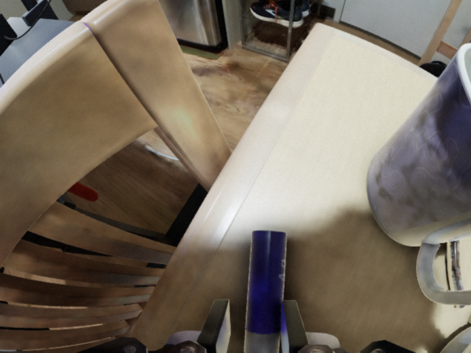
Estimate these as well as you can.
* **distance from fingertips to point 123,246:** 12 centimeters
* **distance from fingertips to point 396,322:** 9 centimeters
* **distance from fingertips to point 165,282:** 6 centimeters
